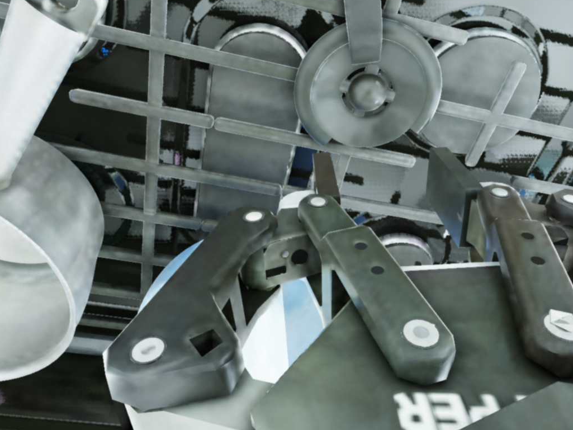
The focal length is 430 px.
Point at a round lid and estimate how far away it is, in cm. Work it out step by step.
Position in the image: (321, 123)
Opposite edges: (325, 33), (440, 72)
Size in pixels = √((440 - 325)² + (72 - 33)²) = 121 px
Actual size ≈ 8.4 cm
Distance = focal length · actual size / size in pixels = 430 · 8.4 / 121 = 29.9 cm
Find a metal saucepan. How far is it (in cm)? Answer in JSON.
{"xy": [20, 225], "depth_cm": 25.0}
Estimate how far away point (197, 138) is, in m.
0.39
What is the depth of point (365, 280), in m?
0.09
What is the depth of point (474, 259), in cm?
13.5
